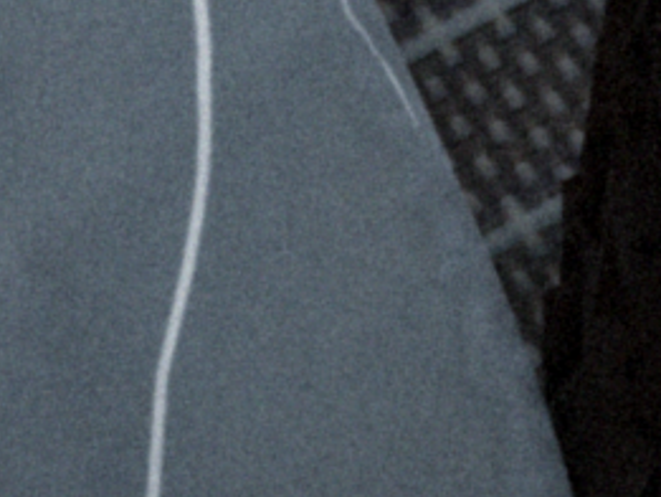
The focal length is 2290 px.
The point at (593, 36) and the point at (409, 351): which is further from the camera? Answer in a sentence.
The point at (593, 36) is deeper.
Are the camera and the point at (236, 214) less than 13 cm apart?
yes
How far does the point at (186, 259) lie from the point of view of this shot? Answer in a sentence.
The depth is 9.3 cm.
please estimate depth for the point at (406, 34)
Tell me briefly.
Close to 14.1 cm.
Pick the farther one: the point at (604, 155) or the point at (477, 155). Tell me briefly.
Probably the point at (477, 155).
